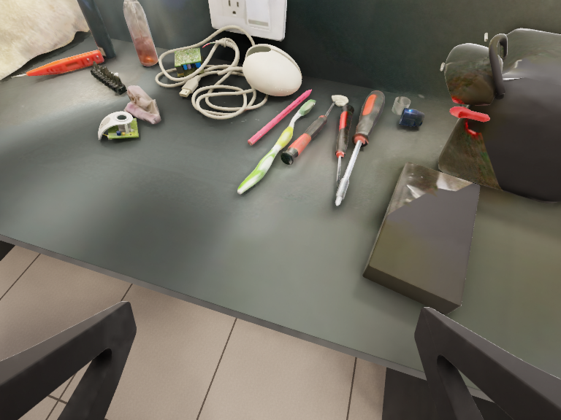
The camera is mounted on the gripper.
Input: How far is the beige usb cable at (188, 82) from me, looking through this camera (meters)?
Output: 0.46 m
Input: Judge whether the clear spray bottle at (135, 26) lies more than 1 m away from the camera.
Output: no
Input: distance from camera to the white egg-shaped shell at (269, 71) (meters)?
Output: 0.41 m
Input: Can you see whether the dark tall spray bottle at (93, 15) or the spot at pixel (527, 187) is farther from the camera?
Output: the dark tall spray bottle at (93, 15)
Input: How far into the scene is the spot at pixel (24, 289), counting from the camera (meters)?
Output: 1.04 m
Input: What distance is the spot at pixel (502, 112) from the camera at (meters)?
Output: 0.28 m
